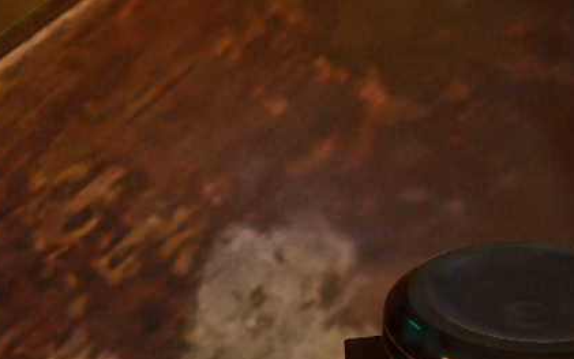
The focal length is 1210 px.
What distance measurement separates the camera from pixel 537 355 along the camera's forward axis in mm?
137

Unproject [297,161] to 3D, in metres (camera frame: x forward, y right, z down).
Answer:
(0.278, 0.002, -0.004)

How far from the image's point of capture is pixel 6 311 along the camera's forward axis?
0.268 metres

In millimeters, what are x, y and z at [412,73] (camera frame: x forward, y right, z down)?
(284, 29, -25)

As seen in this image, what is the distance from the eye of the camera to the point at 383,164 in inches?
10.93

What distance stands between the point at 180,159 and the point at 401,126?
5.2 centimetres

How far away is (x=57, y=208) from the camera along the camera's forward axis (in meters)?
0.274

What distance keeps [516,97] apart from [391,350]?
0.476ft

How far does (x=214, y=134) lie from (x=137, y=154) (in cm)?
1.9

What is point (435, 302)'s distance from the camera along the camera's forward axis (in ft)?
0.493

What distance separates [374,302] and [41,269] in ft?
0.246

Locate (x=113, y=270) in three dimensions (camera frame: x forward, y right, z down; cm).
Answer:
(27.0, -3.9, 2.1)

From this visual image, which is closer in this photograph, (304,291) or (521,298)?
(521,298)

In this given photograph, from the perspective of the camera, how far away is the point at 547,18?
288mm

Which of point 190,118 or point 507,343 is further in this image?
point 190,118

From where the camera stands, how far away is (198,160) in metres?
0.278

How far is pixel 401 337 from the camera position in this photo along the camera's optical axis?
146mm

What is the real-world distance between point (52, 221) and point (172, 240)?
0.091 ft

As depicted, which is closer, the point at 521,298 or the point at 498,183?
the point at 521,298

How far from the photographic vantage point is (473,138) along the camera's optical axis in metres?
0.279
